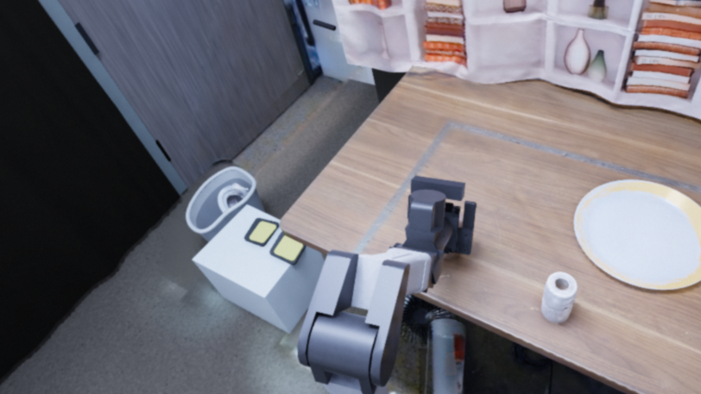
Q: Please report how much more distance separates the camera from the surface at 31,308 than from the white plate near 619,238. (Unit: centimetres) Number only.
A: 111
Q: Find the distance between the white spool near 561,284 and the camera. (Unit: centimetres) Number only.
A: 80
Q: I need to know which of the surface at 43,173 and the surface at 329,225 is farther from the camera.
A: surface at 43,173
